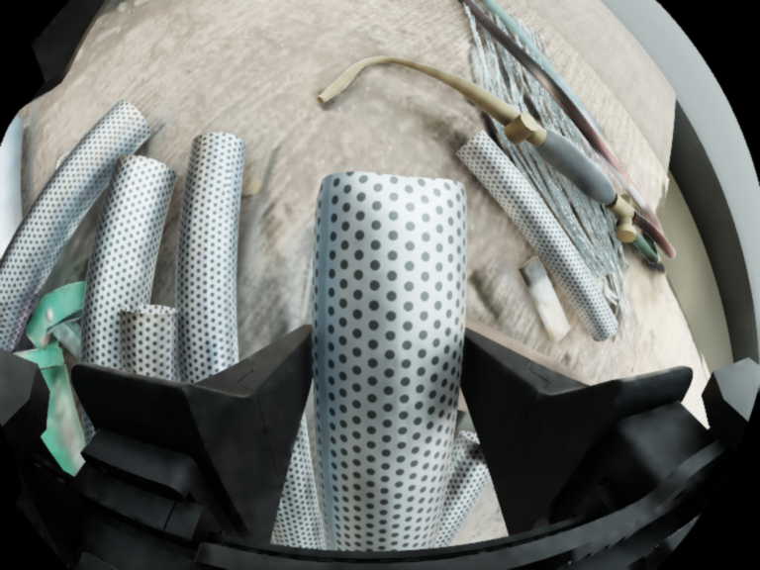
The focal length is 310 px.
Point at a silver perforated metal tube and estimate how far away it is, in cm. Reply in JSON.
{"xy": [386, 331], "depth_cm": 7.9}
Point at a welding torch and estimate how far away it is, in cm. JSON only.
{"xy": [570, 157], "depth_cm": 23.9}
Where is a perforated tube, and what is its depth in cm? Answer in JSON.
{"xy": [480, 154], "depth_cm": 23.0}
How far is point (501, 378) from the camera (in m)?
0.08
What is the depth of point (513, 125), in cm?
22.3
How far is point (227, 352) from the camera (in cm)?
17.4
